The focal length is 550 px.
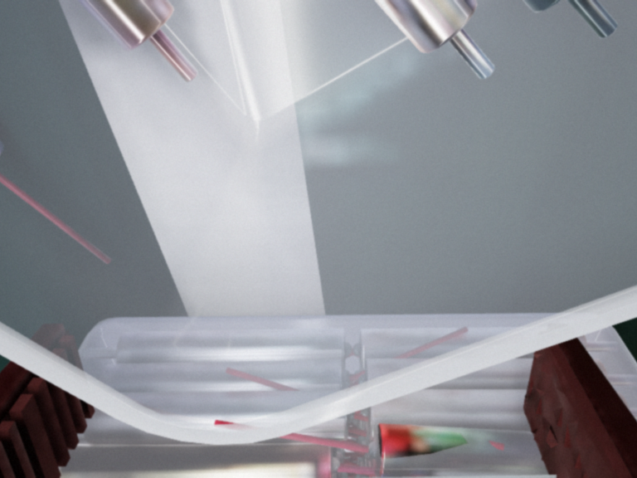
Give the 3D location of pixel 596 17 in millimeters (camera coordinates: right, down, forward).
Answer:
(41, -32, 79)

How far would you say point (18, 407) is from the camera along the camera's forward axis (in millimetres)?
92

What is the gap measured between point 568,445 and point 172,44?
0.097 meters

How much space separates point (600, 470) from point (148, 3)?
10.1 centimetres

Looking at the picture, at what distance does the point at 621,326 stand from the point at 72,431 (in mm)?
147

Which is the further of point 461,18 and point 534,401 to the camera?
point 534,401

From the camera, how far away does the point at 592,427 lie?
0.275 feet

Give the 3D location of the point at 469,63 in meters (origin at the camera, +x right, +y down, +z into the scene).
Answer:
(0.025, -0.029, 0.089)

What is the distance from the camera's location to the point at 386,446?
4.47 inches

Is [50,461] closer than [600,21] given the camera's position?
No

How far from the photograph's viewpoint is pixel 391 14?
0.084m

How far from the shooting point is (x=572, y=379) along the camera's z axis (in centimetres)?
9.3

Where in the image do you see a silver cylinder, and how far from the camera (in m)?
(595, 15), 0.079 m

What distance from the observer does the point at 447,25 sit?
82 millimetres

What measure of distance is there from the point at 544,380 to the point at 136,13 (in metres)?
0.096

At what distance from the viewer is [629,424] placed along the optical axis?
0.083m

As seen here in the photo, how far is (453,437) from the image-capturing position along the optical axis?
0.116m
